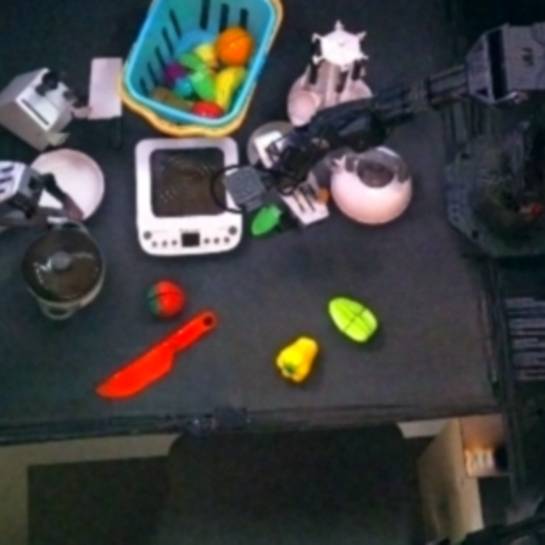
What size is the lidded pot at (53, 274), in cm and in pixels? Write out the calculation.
Actual size ~ 11.5 cm
Opposite edges: (35, 294), (92, 236)
Size in pixels = sqrt((92 - 35)**2 + (294 - 236)**2) = 81 px
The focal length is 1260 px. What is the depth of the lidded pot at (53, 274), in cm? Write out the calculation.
Distance = focal length * actual size / size in pixels = 1260 * 11.5 / 81 = 178.9 cm
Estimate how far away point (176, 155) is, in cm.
191.3
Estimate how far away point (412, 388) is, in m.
1.859
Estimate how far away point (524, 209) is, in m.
1.863
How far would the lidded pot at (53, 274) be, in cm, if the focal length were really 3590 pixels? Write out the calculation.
Distance = focal length * actual size / size in pixels = 3590 * 11.5 / 81 = 509.7 cm
